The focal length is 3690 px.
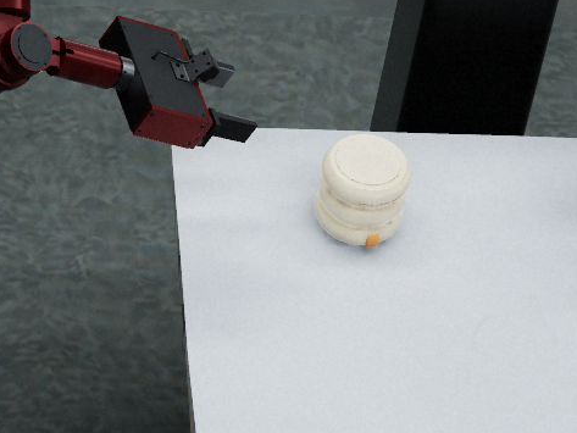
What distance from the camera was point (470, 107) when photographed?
4.624m

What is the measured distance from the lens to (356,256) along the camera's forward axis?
430.7 cm

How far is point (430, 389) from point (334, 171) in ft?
0.926

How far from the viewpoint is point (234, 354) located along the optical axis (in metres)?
4.176

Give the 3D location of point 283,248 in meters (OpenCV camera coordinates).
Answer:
(-0.006, 0.037, 4.300)

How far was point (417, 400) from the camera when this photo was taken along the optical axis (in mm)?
4166

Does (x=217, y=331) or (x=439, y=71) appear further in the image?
(x=439, y=71)

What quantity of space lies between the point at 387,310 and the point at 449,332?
0.076 meters

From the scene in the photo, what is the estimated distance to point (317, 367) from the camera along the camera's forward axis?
417.9cm

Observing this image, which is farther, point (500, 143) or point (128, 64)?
point (500, 143)

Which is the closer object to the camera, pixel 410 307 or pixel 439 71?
pixel 410 307

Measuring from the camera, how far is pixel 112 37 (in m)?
4.137

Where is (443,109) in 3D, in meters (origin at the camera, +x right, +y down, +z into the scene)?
(0.194, -0.134, 4.621)

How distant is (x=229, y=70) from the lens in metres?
4.208

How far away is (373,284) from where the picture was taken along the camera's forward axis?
428.0 centimetres

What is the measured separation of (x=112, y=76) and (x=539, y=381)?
60.6 centimetres

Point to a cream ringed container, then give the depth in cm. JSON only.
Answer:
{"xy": [358, 216], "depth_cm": 427.4}

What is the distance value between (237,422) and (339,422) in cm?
11.6
